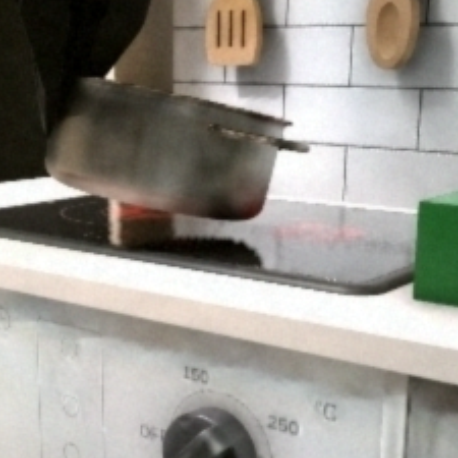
How wide does the silver pot measure? Tell me briefly.
2.1 inches wide.

Taking depth into account, what's the distance between the silver pot @ (167, 157) and the wooden spoon @ (393, 33)? Tell me briefly.
That's roughly 8.5 inches.

Tell me how far into the scene the silver pot sits, measured from the camera. Tell me briefly.
16.7 inches.

